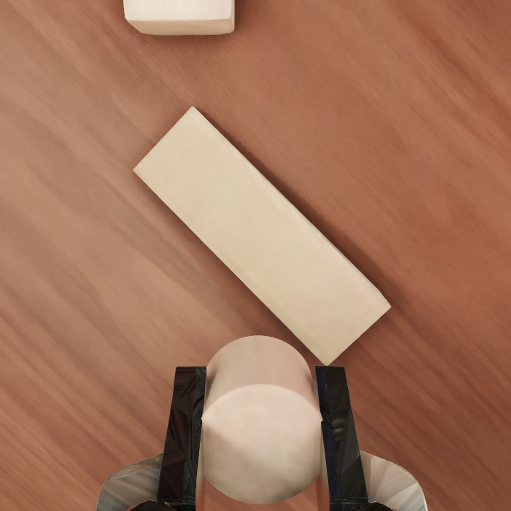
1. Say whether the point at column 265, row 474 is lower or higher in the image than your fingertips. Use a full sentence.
In the image, the point at column 265, row 474 appears lower than the fingertips.
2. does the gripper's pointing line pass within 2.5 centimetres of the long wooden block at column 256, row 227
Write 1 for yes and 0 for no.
1
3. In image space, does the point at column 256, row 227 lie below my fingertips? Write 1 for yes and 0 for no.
0.
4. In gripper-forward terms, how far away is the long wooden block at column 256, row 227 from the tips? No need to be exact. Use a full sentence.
The gripper's remaining advance to be level with the long wooden block at column 256, row 227 is 6 centimetres.
